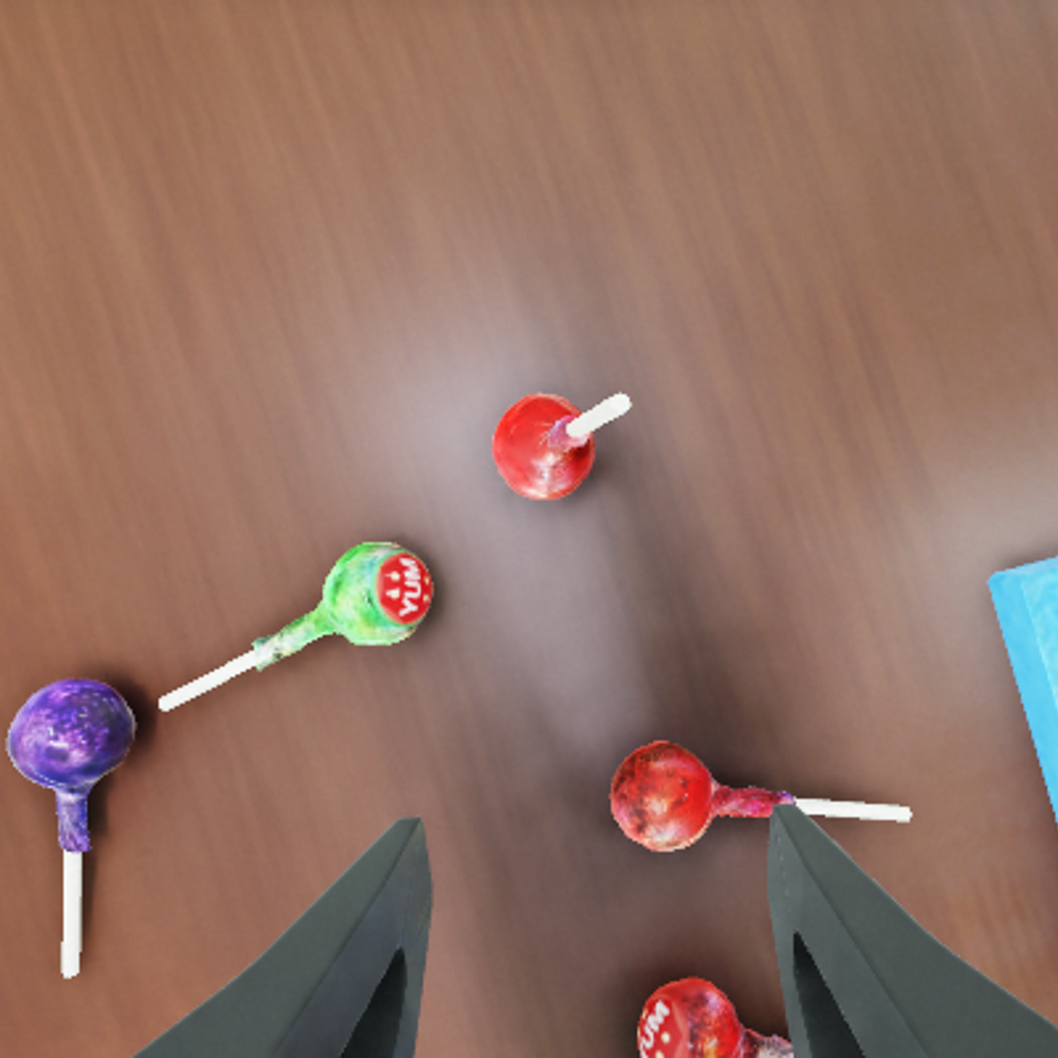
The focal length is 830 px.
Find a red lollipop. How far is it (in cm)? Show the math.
Pixel: (535, 435)
Edge pixels: (560, 396), (560, 496)
Span in the image = 496 - 396 = 100 px
Real span ≈ 2.5 cm
Depth = focal length · real span / span in the image = 830 · 2.5 / 100 = 20.8 cm
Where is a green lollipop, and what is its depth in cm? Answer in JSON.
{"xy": [400, 585], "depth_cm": 20.1}
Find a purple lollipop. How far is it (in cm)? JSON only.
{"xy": [75, 736], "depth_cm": 19.7}
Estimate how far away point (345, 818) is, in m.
0.222
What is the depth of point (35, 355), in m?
0.223
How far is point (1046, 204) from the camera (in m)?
0.233
